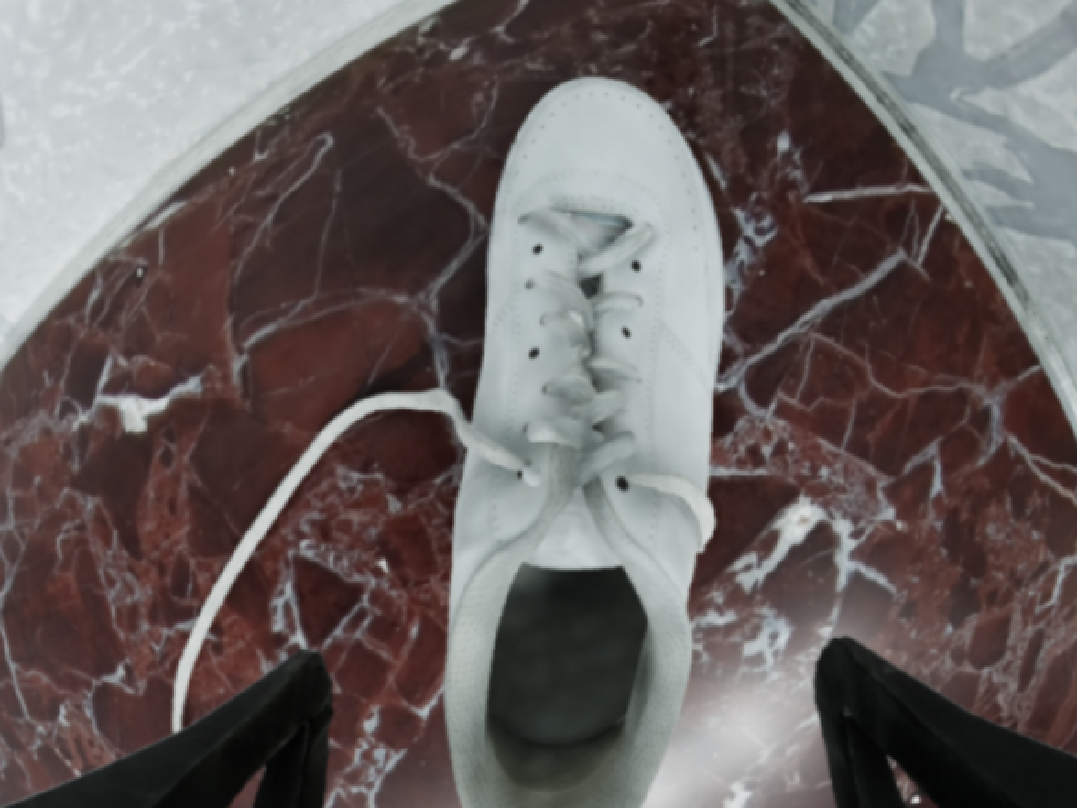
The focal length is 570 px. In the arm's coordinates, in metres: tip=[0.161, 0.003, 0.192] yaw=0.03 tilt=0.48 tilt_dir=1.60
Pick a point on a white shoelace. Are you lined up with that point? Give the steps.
White shoelace: pixel (519, 462)
Spot straight below the gripper: (574, 566)
Error right in the image ~ -0.011 m
Error up in the image ~ 0.041 m
Image right, in the arm's axes = (cos(yaw), sin(yaw)) = (cos(0.03), sin(0.03)) = (1.000, 0.030)
Image up, in the arm's axes = (-sin(yaw), cos(yaw)) = (-0.030, 1.000)
Move = error right * image right + error up * image up = -0.011 * (1.000, 0.030) + 0.041 * (-0.030, 1.000) = (-0.012, 0.041) m
New position = tip + move = (0.161, 0.003) + (-0.012, 0.041) = (0.149, 0.044) m
Distance to move = sqrt((-0.012)**2 + 0.041**2) = 0.043 m
Lined up (within 0.02 m)? 0.043 >= 0.02, so no
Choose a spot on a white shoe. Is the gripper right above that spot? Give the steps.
White shoe: pixel (603, 667)
Spot straight below the gripper: (574, 566)
Error right in the image ~ 0.010 m
Error up in the image ~ -0.040 m
Image right, in the arm's axes = (cos(yaw), sin(yaw)) = (cos(0.03), sin(0.03)) = (1.000, 0.030)
Image up, in the arm's axes = (-sin(yaw), cos(yaw)) = (-0.030, 1.000)
Move = error right * image right + error up * image up = 0.010 * (1.000, 0.030) + (-0.040) * (-0.030, 1.000) = (0.011, -0.040) m
New position = tip + move = (0.161, 0.003) + (0.011, -0.040) = (0.172, -0.037) m
Distance to move = sqrt(0.011**2 + (-0.040)**2) = 0.041 m
Lined up (within 0.02 m)? 0.041 >= 0.02, so no
